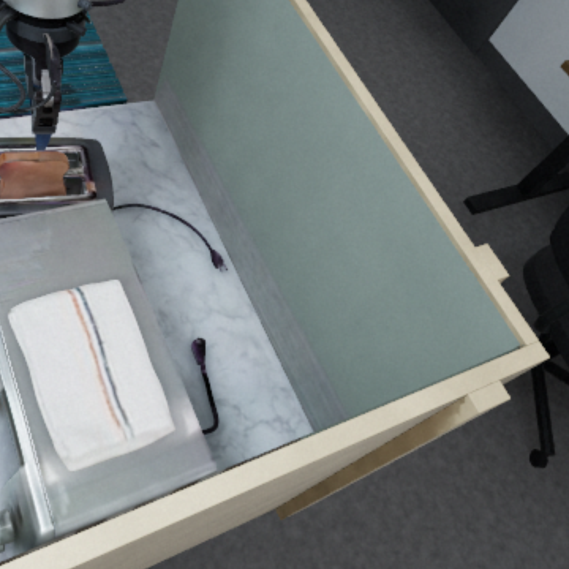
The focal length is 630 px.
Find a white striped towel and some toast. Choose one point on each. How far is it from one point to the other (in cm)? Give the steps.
White striped towel: at (78, 326), depth ≈ 74.5 cm
Toast: at (24, 169), depth ≈ 82.0 cm
Difference across the image ≈ 21.0 cm
Depth difference = 82.0 − 74.5 = 7.5 cm
Total distance = √(difference across the image² + depth difference²) = √(21.0² + 7.5²) = 22.3 cm
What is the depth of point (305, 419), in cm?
99.6
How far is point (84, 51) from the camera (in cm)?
133.5
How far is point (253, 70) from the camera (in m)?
0.926
